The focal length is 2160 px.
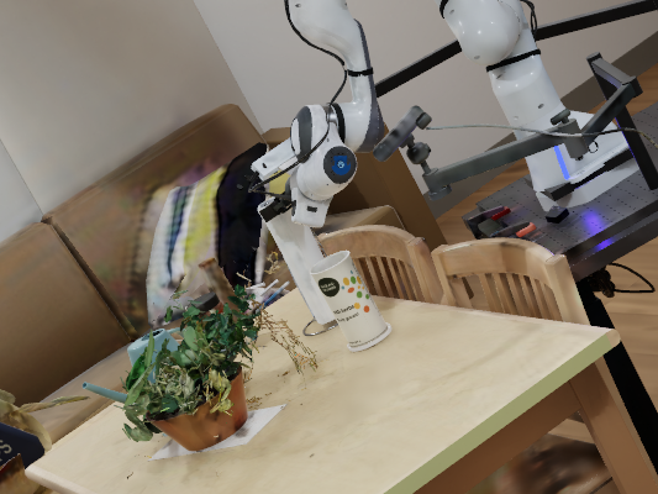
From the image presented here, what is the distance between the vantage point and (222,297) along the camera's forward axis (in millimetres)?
5692

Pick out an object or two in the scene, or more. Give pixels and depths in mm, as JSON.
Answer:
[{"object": "white paper", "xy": [259, 422], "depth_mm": 4116}, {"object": "white can", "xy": [333, 285], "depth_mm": 4184}, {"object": "green plant", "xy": [208, 373], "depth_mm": 4078}]

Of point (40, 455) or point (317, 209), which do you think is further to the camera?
point (40, 455)

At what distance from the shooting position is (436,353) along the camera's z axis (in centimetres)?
399.2

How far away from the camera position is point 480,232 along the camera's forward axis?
4464 mm

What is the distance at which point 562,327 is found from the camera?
3794 millimetres

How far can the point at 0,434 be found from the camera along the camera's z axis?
554.5cm

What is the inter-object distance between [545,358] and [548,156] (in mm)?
638

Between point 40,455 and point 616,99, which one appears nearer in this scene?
point 616,99

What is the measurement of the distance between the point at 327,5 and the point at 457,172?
558mm

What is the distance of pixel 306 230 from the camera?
4.443 metres

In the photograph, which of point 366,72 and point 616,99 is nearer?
point 616,99

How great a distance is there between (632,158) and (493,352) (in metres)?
0.609

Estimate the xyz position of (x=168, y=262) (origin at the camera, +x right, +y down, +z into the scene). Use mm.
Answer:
(-473, 45, 6352)

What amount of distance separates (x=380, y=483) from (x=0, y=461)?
2.214 meters

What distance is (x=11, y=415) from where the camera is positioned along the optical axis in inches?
227.47

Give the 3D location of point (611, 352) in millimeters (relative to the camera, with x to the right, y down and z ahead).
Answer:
(569, 212, 4335)

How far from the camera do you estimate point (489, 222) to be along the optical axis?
4.478 meters
